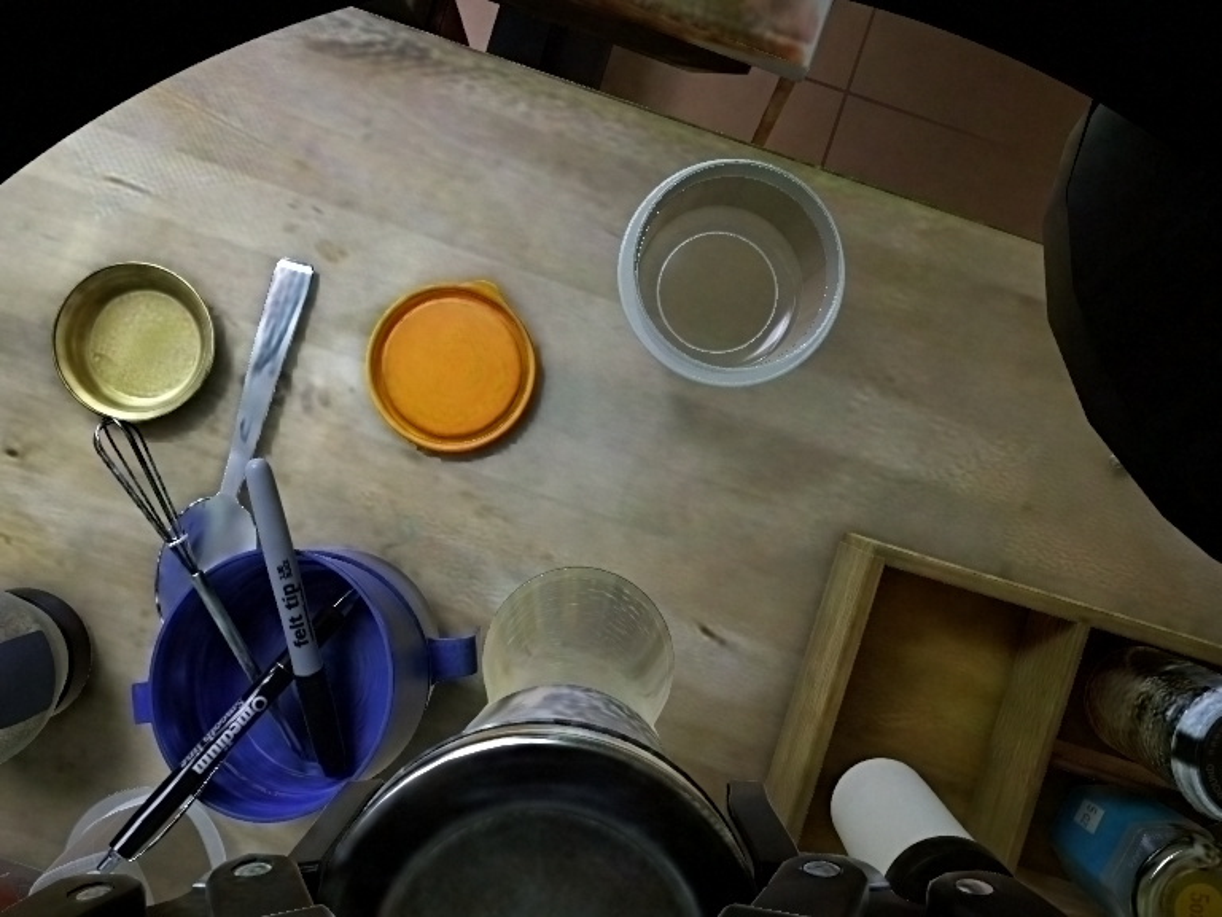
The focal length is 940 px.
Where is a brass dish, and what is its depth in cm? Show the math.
Pixel: (150, 346)
Endpoints: (75, 285), (189, 399)
Apparent span = sqrt((189 - 75)^2 + (399 - 285)^2) = 161 px
True span ≈ 7.5 cm
Distance = focal length * true span / apparent span = 940 * 7.5 / 161 = 43.8 cm
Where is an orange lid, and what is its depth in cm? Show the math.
Pixel: (463, 379)
Endpoints: (403, 296), (497, 438)
Apparent span = sqrt((497 - 403)^2 + (438 - 296)^2) = 170 px
True span ≈ 8.1 cm
Distance = focal length * true span / apparent span = 940 * 8.1 / 170 = 44.8 cm
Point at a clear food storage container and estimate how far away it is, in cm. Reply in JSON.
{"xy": [705, 319], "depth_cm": 45.1}
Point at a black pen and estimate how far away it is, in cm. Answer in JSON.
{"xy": [282, 672], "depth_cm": 39.0}
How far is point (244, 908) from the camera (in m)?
0.115
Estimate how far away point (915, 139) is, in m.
1.354
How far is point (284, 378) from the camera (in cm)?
45.2
